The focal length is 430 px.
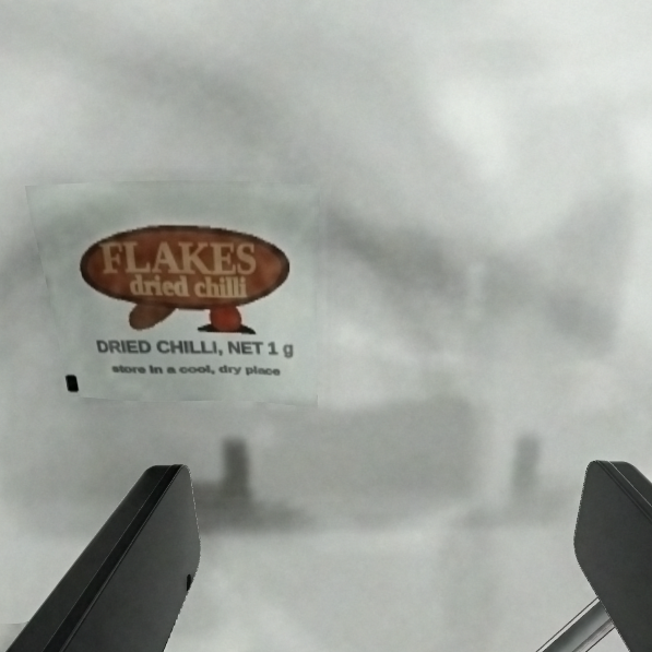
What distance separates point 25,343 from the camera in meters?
0.108

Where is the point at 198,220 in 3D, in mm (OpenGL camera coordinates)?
(-26, 22, -95)

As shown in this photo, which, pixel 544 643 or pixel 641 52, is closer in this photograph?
pixel 641 52

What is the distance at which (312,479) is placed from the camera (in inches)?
4.45

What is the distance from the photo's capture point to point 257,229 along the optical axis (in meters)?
0.094

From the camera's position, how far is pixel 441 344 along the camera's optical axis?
10.1cm

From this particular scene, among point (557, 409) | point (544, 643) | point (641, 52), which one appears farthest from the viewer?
point (544, 643)

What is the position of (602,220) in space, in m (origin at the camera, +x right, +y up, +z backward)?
(0.060, 0.023, -0.091)

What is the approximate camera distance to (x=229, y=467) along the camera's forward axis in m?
0.114

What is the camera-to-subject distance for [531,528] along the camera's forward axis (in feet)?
0.369

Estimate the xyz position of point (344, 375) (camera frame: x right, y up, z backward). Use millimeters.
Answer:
(5, -12, -104)

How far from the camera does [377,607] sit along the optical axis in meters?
0.124

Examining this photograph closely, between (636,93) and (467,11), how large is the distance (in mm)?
37

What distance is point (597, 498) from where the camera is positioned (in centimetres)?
6.6

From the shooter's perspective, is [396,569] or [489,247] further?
[396,569]

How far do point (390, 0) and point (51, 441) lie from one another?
0.126 metres

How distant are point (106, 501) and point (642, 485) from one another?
4.92 inches

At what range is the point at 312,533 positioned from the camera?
0.118m

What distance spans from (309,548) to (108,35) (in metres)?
0.127

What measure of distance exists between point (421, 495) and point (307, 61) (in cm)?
10.4

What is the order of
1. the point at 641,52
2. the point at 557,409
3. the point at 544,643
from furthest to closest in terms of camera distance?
the point at 544,643 → the point at 557,409 → the point at 641,52

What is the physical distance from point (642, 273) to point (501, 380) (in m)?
0.039
